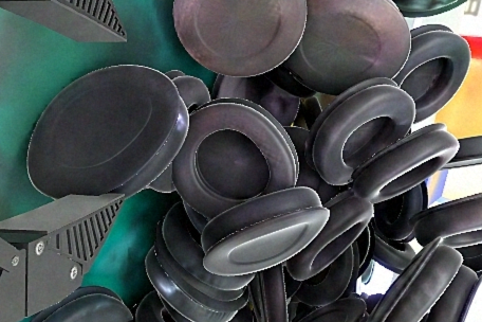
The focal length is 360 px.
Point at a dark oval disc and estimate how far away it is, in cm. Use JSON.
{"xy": [111, 142], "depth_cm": 20.1}
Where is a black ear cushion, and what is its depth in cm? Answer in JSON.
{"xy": [426, 273], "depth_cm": 22.9}
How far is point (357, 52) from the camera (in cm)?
27.6
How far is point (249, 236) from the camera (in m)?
0.224
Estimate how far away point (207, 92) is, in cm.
29.2
